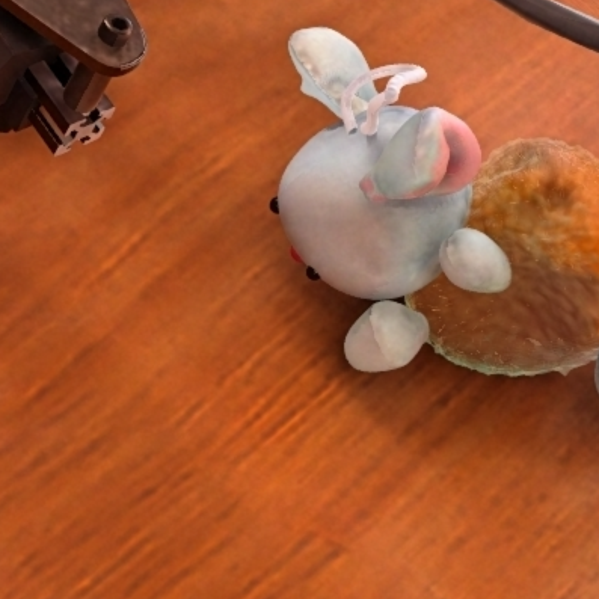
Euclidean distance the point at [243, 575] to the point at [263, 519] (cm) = 1.3
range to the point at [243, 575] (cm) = 60.0
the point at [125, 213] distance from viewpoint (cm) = 64.6
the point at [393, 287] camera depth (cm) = 62.2
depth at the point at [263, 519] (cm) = 60.9
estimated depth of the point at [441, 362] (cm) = 64.4
